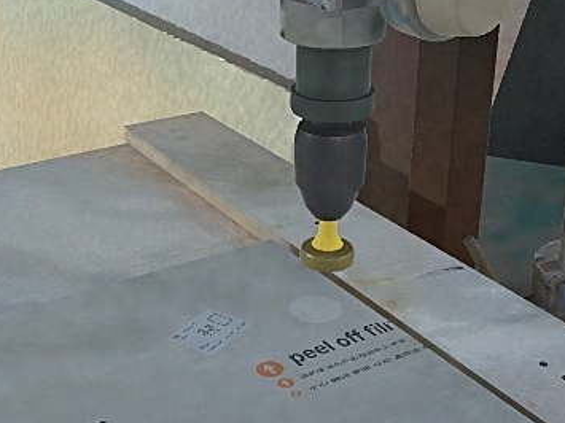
Q1. Along the viewing direction, how far away is the spot at (158, 409)?
A1. 57.7 cm

Q2. I need to know which of the spot at (0, 50) and the spot at (363, 399) is farther from the camera.
A2. The spot at (0, 50)

Q3. Distance of the spot at (48, 108) from the lens?
A3. 153.1 cm

